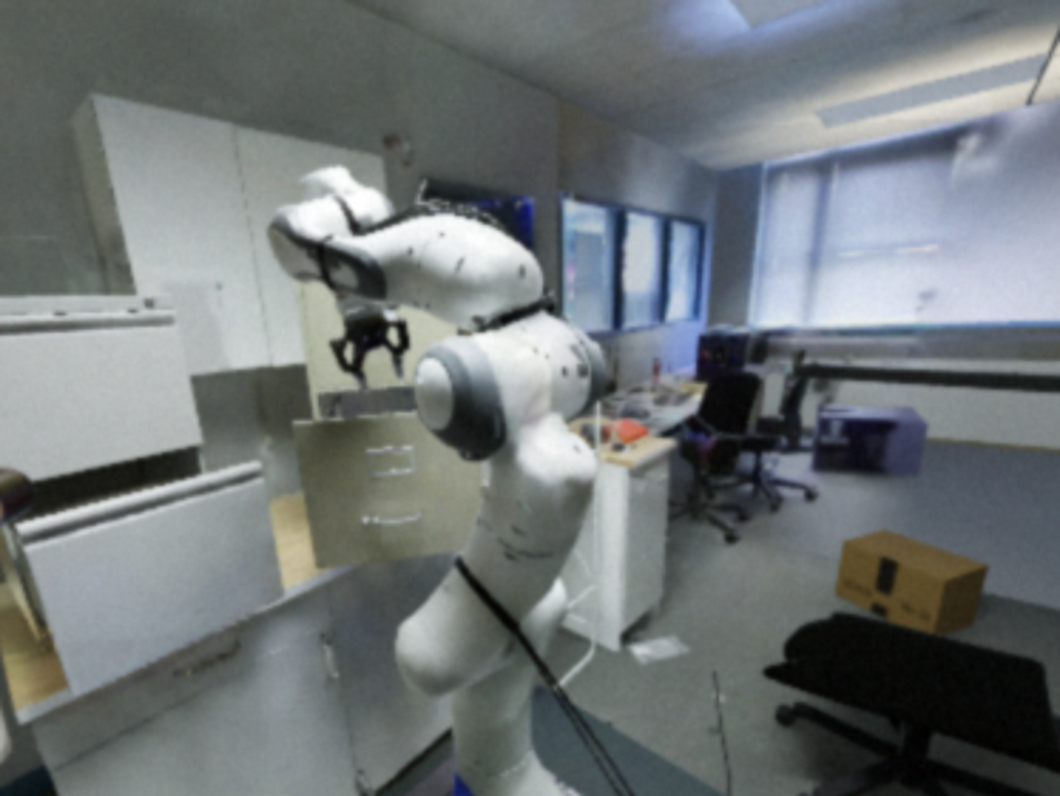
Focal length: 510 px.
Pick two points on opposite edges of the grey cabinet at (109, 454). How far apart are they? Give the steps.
Actual span ≈ 69.6 cm
Opposite edges: (54, 296), (177, 647)
Apparent span = √((177 - 54)² + (647 - 296)²) = 372 px
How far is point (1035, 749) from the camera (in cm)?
117.7
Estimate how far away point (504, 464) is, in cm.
49.5
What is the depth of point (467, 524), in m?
1.043
